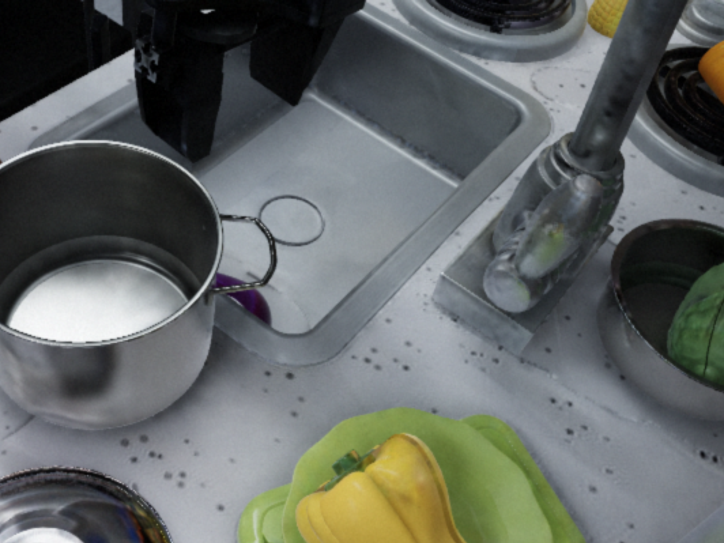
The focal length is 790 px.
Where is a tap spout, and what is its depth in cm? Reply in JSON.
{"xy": [615, 82], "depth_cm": 29.6}
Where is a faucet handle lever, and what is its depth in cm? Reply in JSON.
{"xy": [536, 261], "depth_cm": 30.5}
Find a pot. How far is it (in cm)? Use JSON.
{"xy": [34, 260], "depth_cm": 33.8}
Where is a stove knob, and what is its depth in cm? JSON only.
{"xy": [723, 14], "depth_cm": 53.7}
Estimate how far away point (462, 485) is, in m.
0.297
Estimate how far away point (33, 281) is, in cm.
34.0
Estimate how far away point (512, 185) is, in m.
0.424
